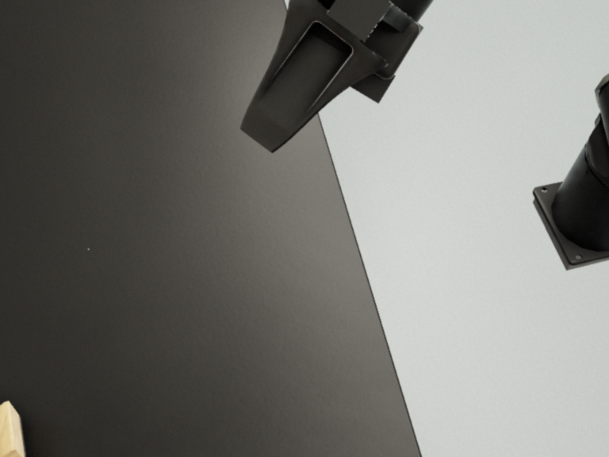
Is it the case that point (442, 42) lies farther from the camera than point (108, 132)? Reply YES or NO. YES
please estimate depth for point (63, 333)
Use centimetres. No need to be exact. around 68 cm
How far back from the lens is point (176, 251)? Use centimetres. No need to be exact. around 72 cm
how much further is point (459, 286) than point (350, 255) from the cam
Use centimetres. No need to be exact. around 84 cm
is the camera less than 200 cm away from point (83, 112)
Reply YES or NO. YES
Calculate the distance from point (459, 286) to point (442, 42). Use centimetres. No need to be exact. around 57 cm
